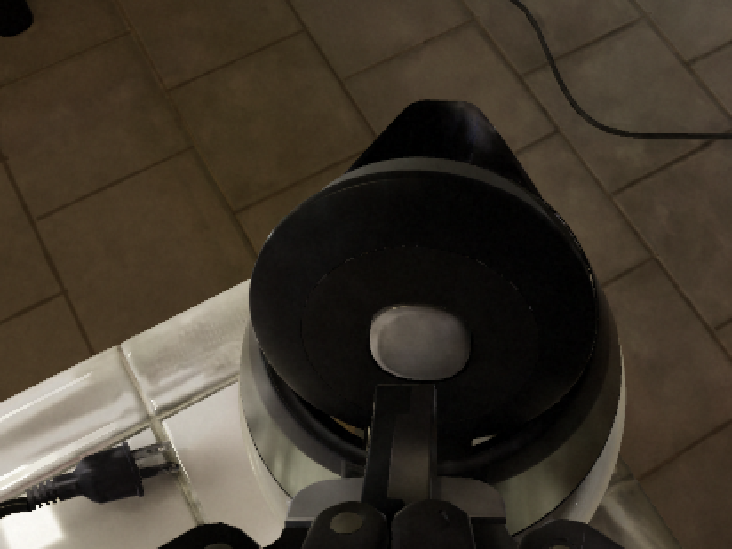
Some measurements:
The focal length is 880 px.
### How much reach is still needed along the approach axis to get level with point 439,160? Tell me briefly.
7.1 cm or so.

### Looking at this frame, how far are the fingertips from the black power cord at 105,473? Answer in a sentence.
The fingertips are 31.2 cm from the black power cord at 105,473.

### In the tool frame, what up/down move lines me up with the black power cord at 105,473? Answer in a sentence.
The gripper's vertical error to the black power cord at 105,473, expressed in its own frame, is 17.1 cm down.

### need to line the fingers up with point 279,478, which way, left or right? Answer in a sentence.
For point 279,478, it's left.

